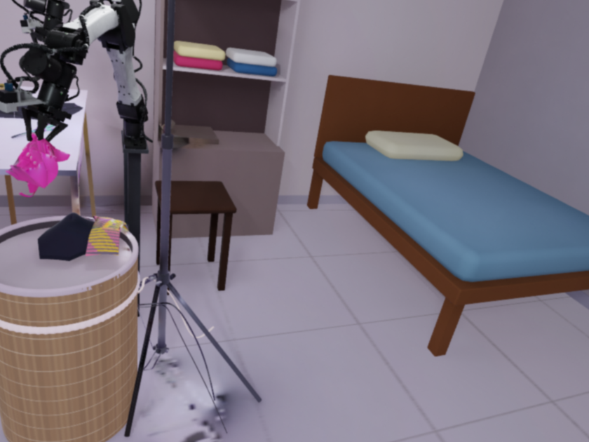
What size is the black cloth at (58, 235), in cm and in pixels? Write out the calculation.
Physical size ≈ 12.9 cm
Edges: (42, 234), (88, 238)
Size in pixels = √((88 - 42)² + (238 - 234)²) = 46 px
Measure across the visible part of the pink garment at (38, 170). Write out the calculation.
Physical size ≈ 10.1 cm
Edges: (18, 156), (53, 180)
Size in pixels = √((53 - 18)² + (180 - 156)²) = 42 px
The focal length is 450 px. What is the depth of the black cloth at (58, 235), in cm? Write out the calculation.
Distance from the camera = focal length · physical size / size in pixels = 450 · 12.9 / 46 = 126.2 cm
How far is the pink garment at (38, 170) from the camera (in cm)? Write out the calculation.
Distance from the camera = focal length · physical size / size in pixels = 450 · 10.1 / 42 = 108.2 cm
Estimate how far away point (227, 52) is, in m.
2.435
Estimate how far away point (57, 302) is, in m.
1.075
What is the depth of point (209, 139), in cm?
243.0
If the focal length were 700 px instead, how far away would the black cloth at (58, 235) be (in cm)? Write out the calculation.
Distance from the camera = focal length · physical size / size in pixels = 700 · 12.9 / 46 = 196.3 cm
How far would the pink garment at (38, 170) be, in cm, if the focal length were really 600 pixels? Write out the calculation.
Distance from the camera = focal length · physical size / size in pixels = 600 · 10.1 / 42 = 144.3 cm
